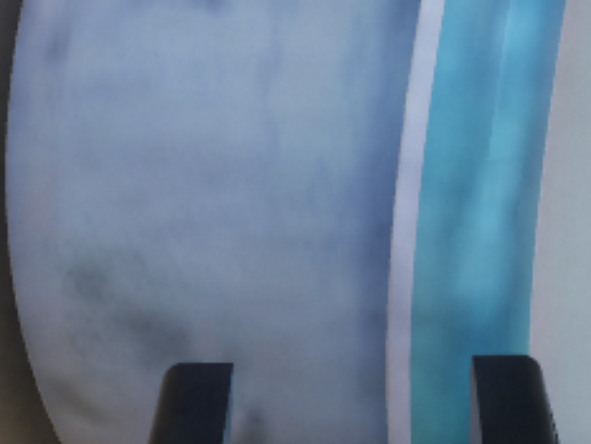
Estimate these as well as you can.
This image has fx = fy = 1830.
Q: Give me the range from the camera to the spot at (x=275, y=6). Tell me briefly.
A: The spot at (x=275, y=6) lies at roughly 21.4cm from the camera.
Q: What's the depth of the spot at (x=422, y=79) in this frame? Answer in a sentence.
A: From the look of it, the spot at (x=422, y=79) is 19.4cm from the camera.
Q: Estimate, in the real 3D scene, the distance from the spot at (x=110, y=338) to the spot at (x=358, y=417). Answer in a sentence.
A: Taking depth into account, the spot at (x=110, y=338) and the spot at (x=358, y=417) are 3.6cm apart.
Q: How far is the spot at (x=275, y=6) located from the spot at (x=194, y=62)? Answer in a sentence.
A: Taking depth into account, the spot at (x=275, y=6) and the spot at (x=194, y=62) are 1.2cm apart.
